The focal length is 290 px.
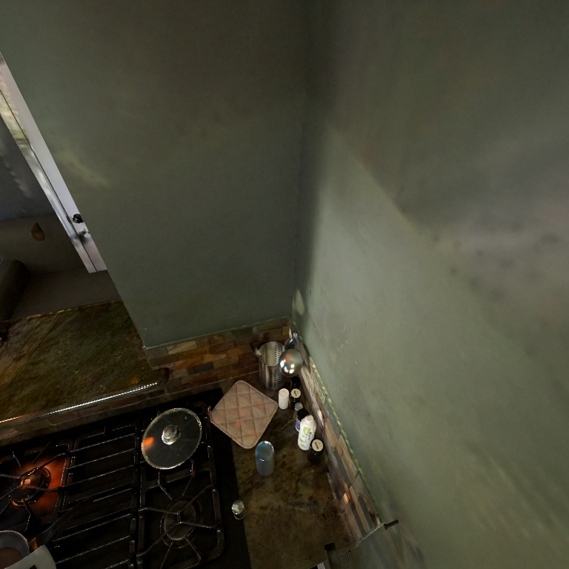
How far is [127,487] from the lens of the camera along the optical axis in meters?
0.92

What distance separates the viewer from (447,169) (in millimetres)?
321

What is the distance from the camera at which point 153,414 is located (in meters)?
1.07

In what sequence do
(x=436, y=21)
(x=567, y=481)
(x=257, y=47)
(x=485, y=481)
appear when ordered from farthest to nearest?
(x=257, y=47) > (x=485, y=481) > (x=436, y=21) > (x=567, y=481)

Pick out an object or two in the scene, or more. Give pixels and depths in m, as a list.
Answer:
- grate (27,527): 0.803 m
- quilted pot holder (253,419): 1.085 m
- ladle (287,363): 0.938 m
- glass lid (172,428): 0.953 m
- can (267,469): 0.907 m

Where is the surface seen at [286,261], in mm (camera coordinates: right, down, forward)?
(6, -72, 921)

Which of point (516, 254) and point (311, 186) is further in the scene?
point (311, 186)

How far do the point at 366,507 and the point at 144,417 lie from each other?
0.82 metres

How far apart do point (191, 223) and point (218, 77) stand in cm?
32.1

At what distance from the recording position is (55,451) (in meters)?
0.99

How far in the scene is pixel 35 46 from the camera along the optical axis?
1.520ft

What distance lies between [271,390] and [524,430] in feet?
3.21

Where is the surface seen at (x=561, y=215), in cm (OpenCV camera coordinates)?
(21.8, -5.4, 22.9)

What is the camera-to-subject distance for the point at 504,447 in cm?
31.9

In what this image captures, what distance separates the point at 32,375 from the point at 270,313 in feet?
2.82

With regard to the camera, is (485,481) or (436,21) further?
(485,481)

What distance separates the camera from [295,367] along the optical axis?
3.052 ft

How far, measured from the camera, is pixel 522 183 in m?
0.25
